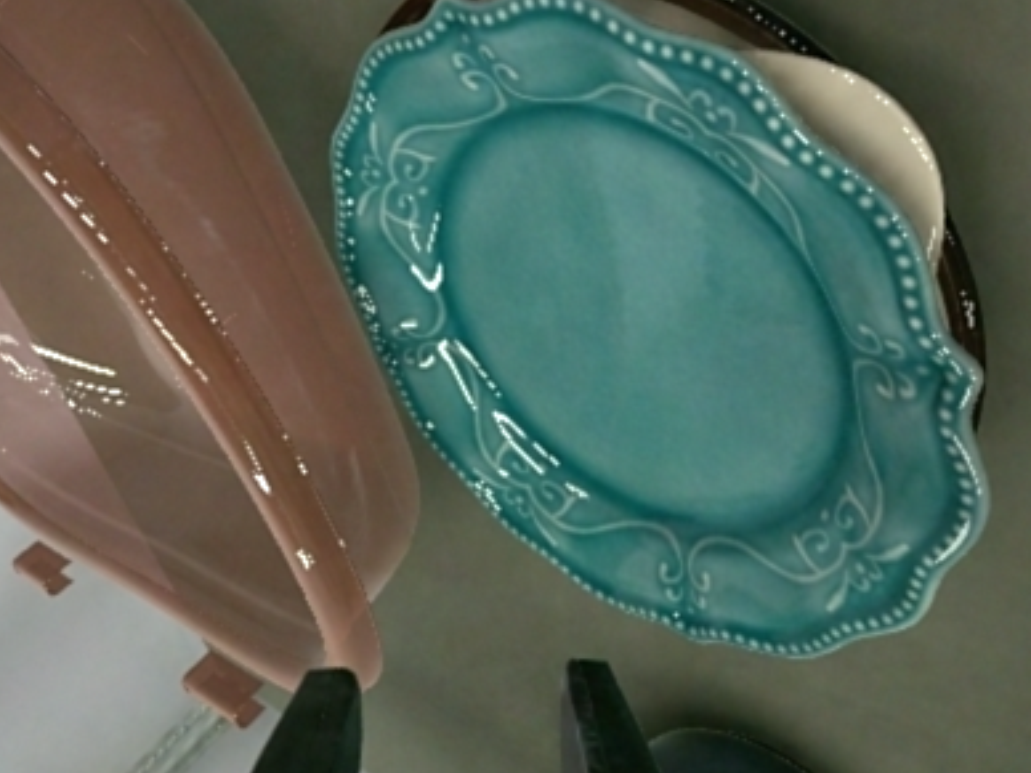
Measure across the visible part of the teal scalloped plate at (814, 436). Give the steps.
Physical size ~ 19.9 cm
Opposite edges: (366, 49), (937, 585)
Apparent size = sqrt((937 - 366)**2 + (585 - 49)**2) = 783 px
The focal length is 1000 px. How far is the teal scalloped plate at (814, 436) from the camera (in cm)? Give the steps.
Depth = focal length * physical size / apparent size = 1000 * 19.9 / 783 = 25.4 cm
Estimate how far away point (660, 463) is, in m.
0.306
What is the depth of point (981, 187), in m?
0.230
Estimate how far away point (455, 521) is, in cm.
48.7
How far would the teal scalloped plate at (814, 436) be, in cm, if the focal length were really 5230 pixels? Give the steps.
Depth = focal length * physical size / apparent size = 5230 * 19.9 / 783 = 132.9 cm
